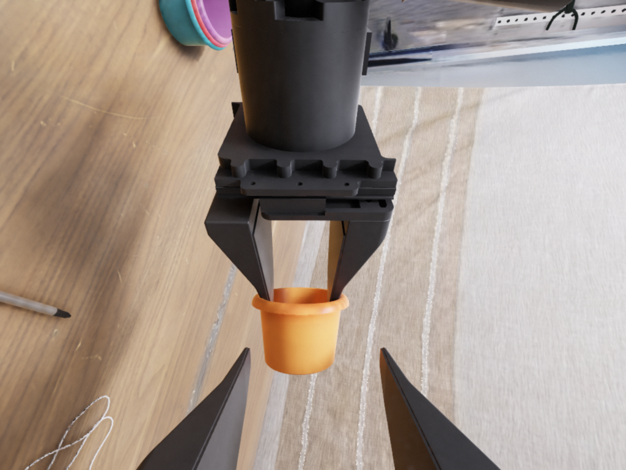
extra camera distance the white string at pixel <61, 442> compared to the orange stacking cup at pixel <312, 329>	0.07m
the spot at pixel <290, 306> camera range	0.16m
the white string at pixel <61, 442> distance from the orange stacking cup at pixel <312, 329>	0.25m
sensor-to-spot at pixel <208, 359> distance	0.42m
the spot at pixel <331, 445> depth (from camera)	0.56m
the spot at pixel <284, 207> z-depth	0.13m
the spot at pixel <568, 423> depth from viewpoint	0.48m
